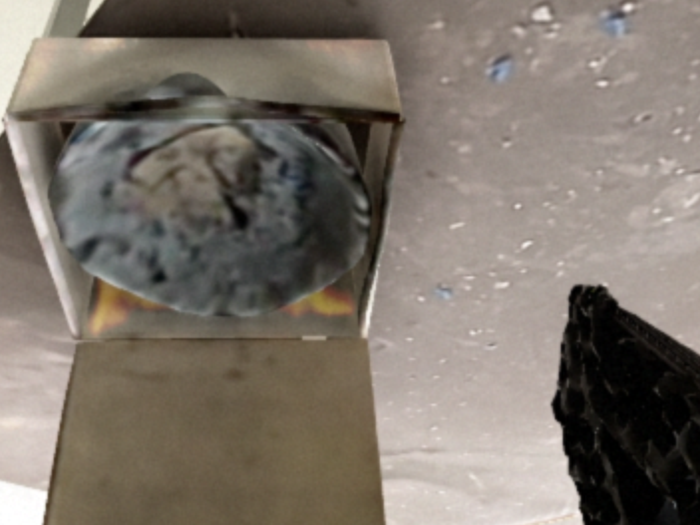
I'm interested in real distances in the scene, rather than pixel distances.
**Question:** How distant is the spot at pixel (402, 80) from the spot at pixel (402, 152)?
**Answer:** 1.5 cm.

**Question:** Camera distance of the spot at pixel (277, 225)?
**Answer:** 12.7 cm.

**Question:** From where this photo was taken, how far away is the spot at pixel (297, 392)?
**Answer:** 12.9 cm.

